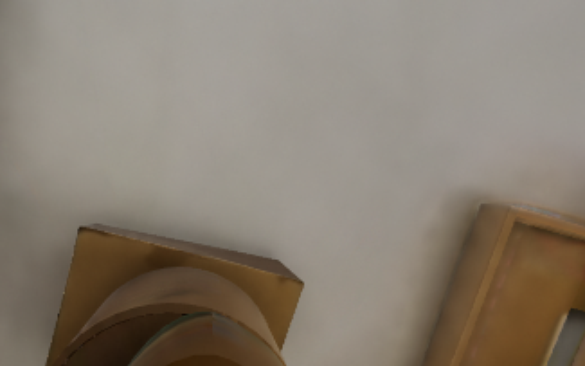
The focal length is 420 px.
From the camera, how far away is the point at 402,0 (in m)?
0.228

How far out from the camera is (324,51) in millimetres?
219

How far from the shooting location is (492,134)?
238mm

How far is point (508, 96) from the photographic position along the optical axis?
9.44 inches

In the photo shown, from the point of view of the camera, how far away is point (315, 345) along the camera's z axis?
0.713 ft

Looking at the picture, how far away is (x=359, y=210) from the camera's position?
0.731ft

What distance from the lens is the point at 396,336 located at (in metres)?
0.228

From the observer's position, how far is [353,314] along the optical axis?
22.2 centimetres

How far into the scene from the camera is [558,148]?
0.246 meters

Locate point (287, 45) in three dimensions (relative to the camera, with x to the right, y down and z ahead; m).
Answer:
(-0.009, -0.059, 0.215)

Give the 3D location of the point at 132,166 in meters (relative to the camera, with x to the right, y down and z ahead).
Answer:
(-0.081, -0.006, 0.197)

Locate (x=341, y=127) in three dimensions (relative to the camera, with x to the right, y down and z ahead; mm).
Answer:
(17, -22, 221)
